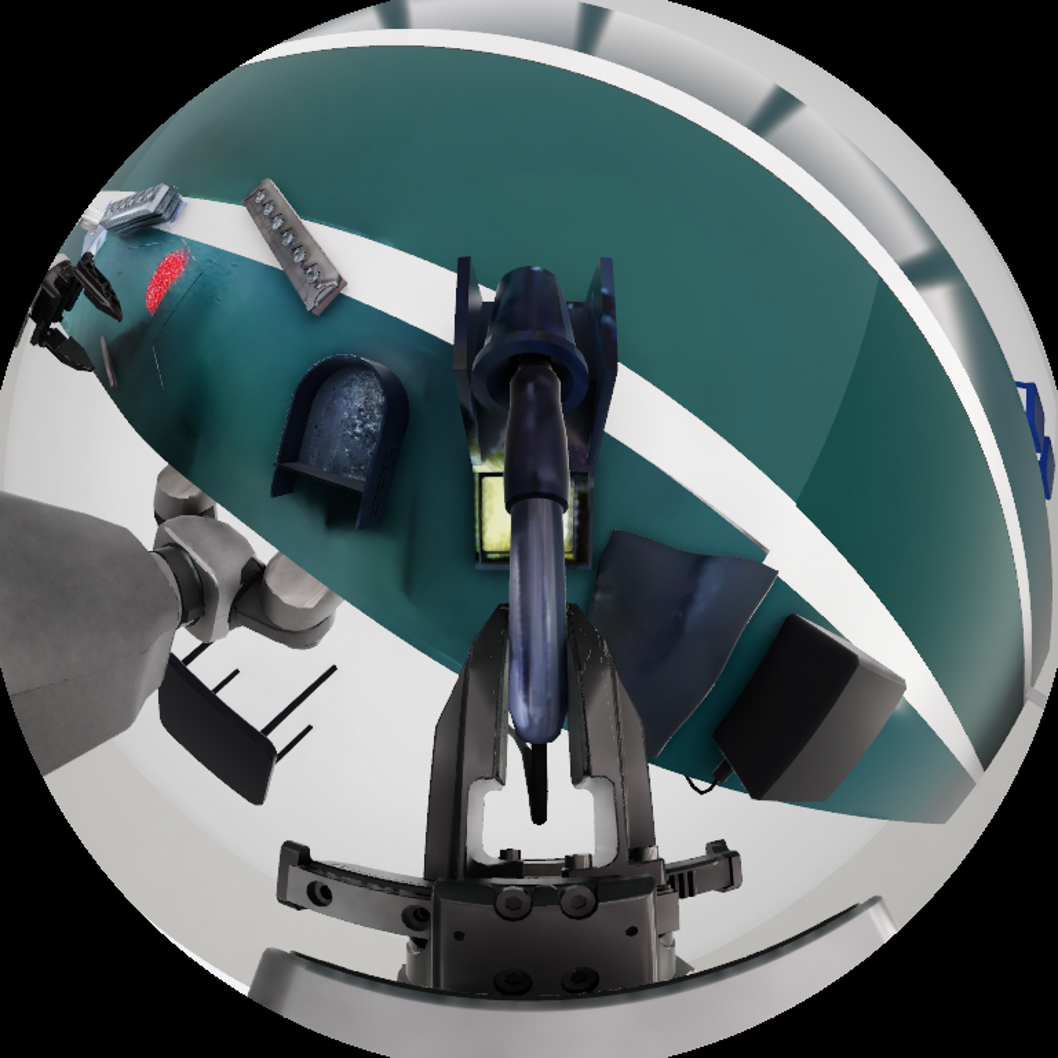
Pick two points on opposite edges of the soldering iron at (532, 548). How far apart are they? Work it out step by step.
Real span: about 1.6 cm
Edges: (509, 548), (564, 548)
Apparent span = 564 - 509 = 55 px
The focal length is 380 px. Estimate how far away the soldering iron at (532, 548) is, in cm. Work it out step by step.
Distance from the camera = focal length * real span / apparent span = 380 * 1.6 / 55 = 11.1 cm
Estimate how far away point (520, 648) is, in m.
0.094
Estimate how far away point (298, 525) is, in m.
0.253
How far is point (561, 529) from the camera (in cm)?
11.0
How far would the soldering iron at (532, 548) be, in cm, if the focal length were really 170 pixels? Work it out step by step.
Distance from the camera = focal length * real span / apparent span = 170 * 1.6 / 55 = 4.9 cm
